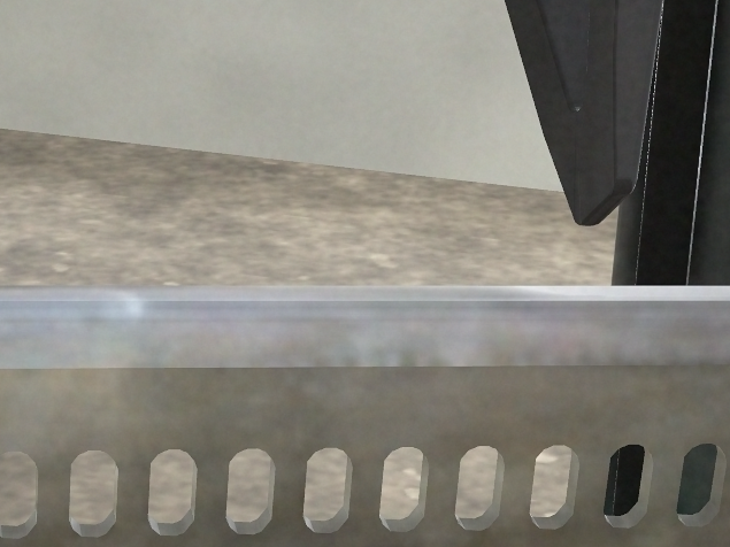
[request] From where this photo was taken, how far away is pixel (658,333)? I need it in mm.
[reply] 481 millimeters
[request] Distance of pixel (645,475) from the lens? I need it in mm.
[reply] 493 millimeters
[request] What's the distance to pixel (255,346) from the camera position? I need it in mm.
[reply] 469 millimeters
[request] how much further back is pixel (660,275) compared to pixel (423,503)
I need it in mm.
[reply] 360 millimeters
